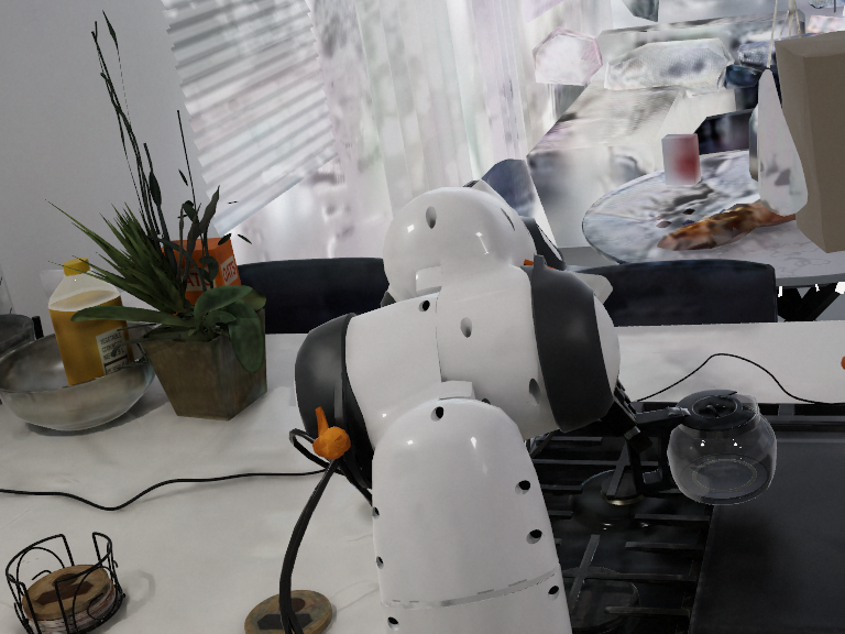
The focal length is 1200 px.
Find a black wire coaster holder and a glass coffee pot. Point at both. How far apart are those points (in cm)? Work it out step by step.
Black wire coaster holder: at (111, 574), depth ~ 139.7 cm
Glass coffee pot: at (736, 458), depth ~ 130.8 cm
Gap across the image ~ 72.5 cm
Depth gap = 139.7 - 130.8 = 8.9 cm
Distance = sqrt(gap across the image**2 + depth gap**2) = sqrt(72.5**2 + 8.9**2) = 73.0 cm
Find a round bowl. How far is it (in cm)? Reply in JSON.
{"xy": [21, 385], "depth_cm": 200.6}
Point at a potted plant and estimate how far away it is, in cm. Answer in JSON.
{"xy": [217, 369], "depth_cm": 182.9}
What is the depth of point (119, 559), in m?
1.53
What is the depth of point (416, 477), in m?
0.68
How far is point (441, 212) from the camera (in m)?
0.83
